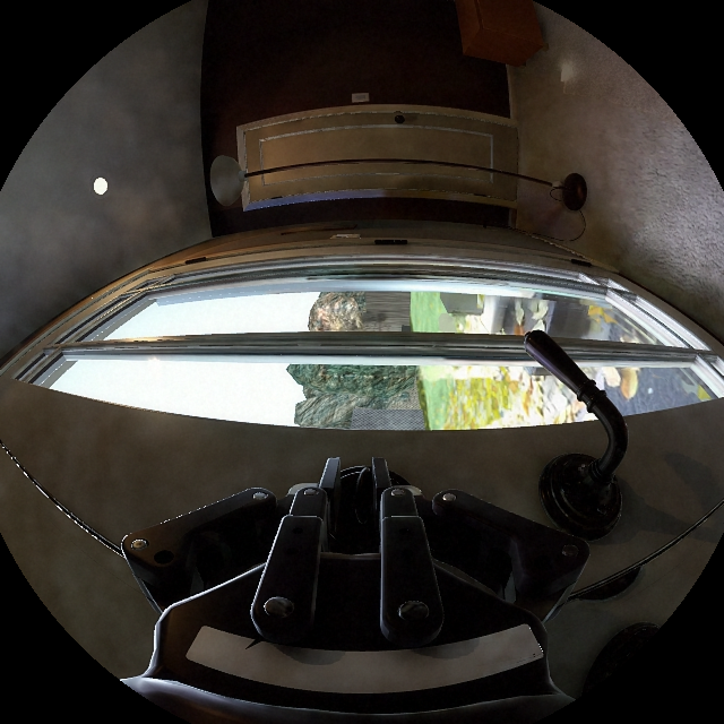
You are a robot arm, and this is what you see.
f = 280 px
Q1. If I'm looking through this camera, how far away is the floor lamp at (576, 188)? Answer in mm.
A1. approximately 888 millimetres

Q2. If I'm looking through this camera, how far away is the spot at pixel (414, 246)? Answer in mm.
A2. approximately 835 millimetres

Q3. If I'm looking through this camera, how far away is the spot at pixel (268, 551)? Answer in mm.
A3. approximately 83 millimetres

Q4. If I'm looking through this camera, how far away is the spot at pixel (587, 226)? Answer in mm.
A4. approximately 916 millimetres

